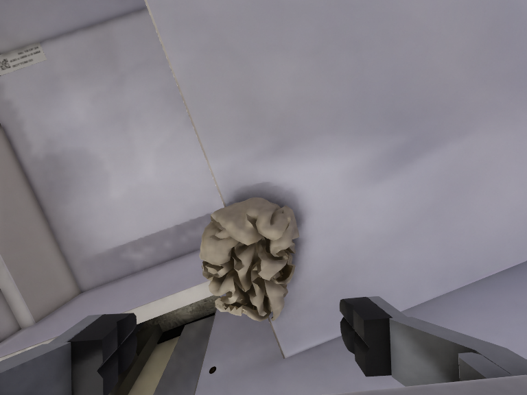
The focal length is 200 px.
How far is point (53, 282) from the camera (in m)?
0.29
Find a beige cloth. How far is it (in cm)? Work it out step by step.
Location: (238, 265)
Opposite edges: (232, 314), (261, 198)
Apparent span = √((261 - 232)² + (314 - 198)²) = 120 px
True span ≈ 8.3 cm
Distance from the camera = focal length · true span / apparent span = 200 · 8.3 / 120 = 13.8 cm
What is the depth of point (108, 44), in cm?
29.3
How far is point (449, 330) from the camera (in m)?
0.06
